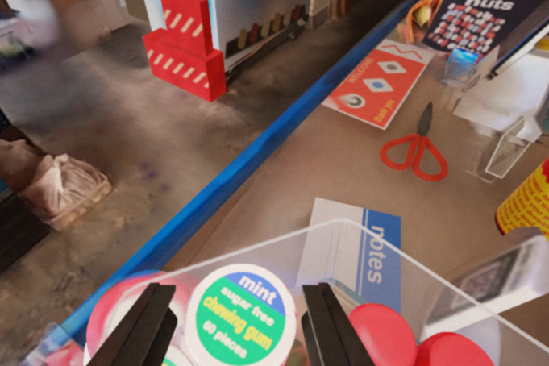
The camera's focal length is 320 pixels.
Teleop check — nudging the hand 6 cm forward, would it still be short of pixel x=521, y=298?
yes
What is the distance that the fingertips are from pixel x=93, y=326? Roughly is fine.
~19 cm
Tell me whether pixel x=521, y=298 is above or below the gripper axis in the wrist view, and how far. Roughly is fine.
down by 9 cm
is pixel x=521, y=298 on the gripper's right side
yes
